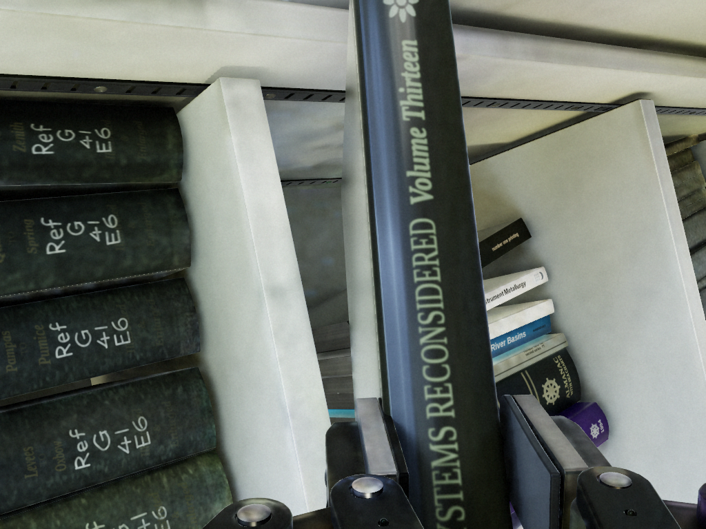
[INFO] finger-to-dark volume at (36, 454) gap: 26 cm
